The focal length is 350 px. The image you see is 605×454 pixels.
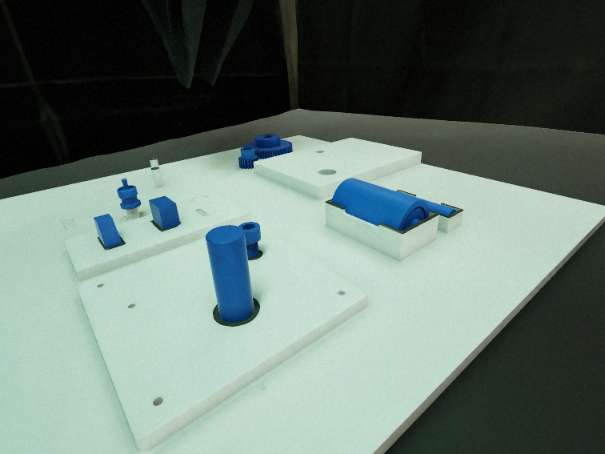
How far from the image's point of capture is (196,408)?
12.1 centimetres

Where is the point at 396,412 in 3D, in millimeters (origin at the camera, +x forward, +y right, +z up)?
(123, 33, -66)

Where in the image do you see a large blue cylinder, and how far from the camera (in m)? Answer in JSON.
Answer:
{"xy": [378, 199], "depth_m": 0.218}

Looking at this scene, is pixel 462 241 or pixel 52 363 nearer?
pixel 52 363

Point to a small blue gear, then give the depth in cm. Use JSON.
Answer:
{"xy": [246, 154], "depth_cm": 38.3}

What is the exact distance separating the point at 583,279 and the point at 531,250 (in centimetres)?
3.0

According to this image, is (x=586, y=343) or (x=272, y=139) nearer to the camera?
(x=586, y=343)

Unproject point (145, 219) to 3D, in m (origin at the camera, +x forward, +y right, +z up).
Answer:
(0.256, -0.116, 0.005)

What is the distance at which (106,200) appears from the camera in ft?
1.042

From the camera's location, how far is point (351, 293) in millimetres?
170

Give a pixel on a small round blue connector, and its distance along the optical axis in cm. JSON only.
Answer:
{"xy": [131, 202], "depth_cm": 26.7}

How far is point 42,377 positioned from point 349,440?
0.414 ft

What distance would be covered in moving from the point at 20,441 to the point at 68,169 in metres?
0.390

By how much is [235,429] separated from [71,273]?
15.5 cm

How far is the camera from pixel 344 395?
0.130 metres

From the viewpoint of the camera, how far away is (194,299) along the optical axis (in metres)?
0.170

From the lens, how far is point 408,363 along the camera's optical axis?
142 mm

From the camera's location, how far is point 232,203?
277mm

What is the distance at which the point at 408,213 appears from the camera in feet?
0.673

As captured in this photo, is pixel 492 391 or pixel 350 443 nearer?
pixel 350 443
